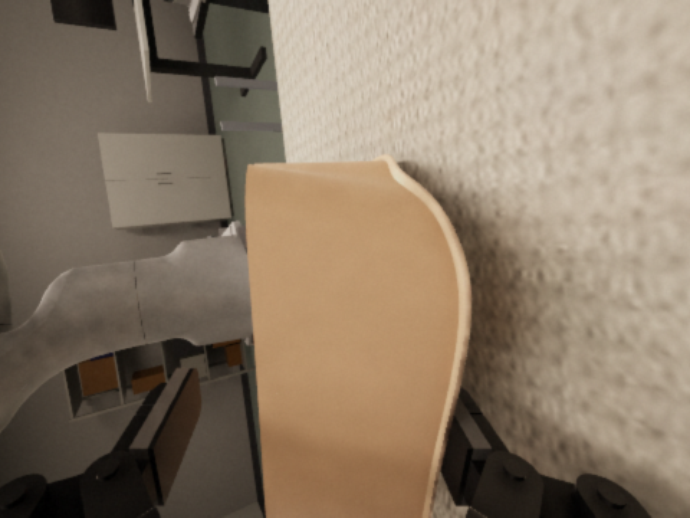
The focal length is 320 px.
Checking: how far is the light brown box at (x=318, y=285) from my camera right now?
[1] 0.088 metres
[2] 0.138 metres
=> 1
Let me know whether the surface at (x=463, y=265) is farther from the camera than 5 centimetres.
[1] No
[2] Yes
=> 2
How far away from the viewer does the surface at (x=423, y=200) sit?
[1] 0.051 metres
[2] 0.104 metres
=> 2
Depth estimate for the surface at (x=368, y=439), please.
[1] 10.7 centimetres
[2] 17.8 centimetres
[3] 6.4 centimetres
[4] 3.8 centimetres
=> 1
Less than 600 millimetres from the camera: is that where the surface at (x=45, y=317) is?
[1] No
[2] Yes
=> 2
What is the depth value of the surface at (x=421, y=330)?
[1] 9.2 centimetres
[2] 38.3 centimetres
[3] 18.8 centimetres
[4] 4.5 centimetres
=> 1
